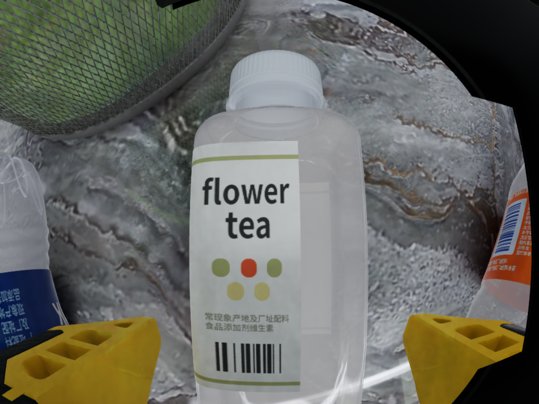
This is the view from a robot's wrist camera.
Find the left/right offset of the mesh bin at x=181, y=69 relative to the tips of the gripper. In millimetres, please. Left: 57 millimetres
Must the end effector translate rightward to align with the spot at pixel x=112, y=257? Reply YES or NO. NO
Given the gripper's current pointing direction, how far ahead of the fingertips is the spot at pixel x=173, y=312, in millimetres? 33 millimetres
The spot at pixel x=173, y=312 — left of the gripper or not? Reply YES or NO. YES
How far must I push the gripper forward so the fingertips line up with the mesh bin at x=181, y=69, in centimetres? 9.0 centimetres
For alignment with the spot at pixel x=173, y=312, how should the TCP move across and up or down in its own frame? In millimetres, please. Left: 54 millimetres, down: 20 millimetres
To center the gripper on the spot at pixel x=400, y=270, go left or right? Right
